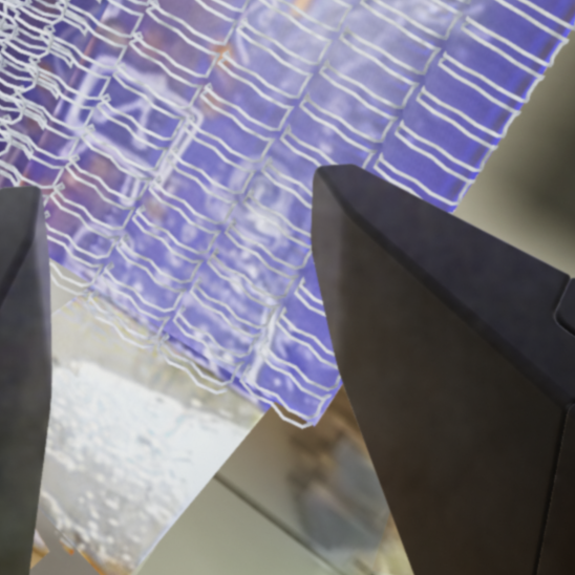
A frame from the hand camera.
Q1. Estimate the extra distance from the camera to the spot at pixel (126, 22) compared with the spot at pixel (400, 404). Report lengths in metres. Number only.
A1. 0.151

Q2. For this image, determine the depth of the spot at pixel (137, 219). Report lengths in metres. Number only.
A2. 0.253

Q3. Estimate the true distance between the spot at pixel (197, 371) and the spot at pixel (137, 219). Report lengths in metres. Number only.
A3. 0.038

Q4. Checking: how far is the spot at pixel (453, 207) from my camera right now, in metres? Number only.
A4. 0.230

